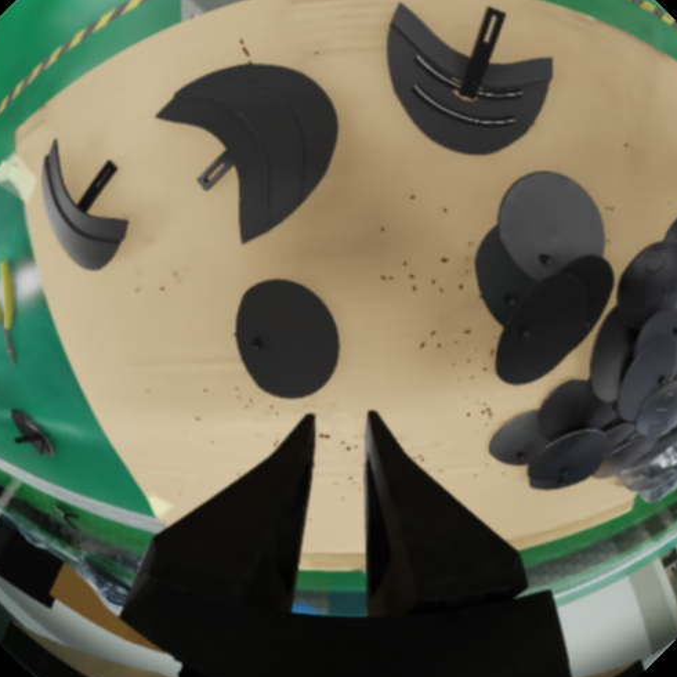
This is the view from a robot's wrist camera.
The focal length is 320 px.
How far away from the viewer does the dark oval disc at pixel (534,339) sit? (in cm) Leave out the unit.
15.0
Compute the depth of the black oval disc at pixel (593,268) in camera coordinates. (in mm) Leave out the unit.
125
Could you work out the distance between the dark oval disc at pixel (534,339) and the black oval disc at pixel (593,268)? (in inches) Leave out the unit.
2.0
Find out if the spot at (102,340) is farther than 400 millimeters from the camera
No
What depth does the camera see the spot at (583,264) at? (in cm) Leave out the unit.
12.4
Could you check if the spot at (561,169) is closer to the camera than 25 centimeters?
Yes
